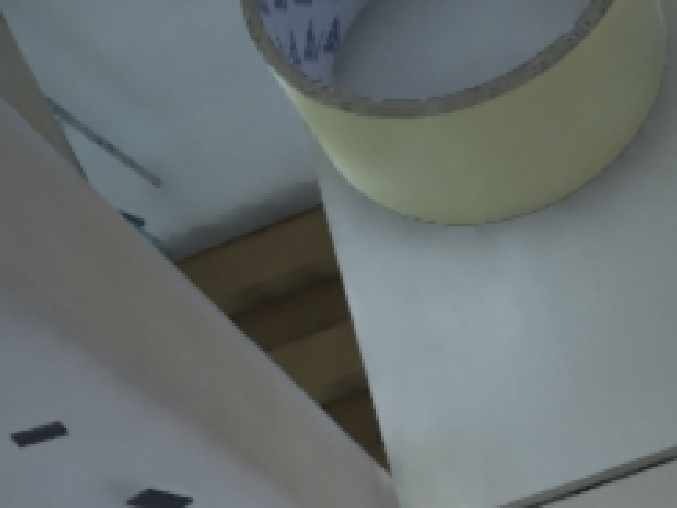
From where this photo was taken, how far away is pixel (1, 476)? I need it in centimeters. Roughly is fine.
Answer:
The camera is separated from pixel (1, 476) by 17 cm.
Farther one, pixel (183, 222) or pixel (653, 106)?
Answer:
Given pixel (183, 222) and pixel (653, 106), the farther one from the lens is pixel (183, 222).
Checking: how far is pixel (189, 415) from my camera right now? I need it in centimeters. Roughly is fine.
Answer:
Pixel (189, 415) is at a depth of 17 cm.
From where this photo was taken, how far away is pixel (562, 271)? I need it in centimeters. Roughly is fine.
Answer:
Pixel (562, 271) appears at a camera distance of 27 cm.
